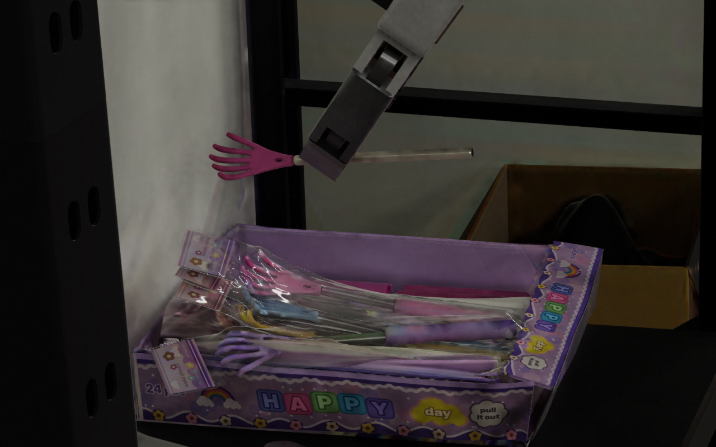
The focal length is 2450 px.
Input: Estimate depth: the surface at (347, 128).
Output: Its depth is about 1.78 meters.
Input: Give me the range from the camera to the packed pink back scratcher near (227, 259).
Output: Roughly 1.81 meters from the viewpoint.
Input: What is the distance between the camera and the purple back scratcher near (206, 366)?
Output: Roughly 1.76 meters.
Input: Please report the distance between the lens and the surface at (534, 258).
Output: Approximately 2.00 meters.
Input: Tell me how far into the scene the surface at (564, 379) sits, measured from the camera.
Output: Estimated at 1.88 meters.
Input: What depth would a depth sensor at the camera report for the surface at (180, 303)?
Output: Looks like 1.85 meters.
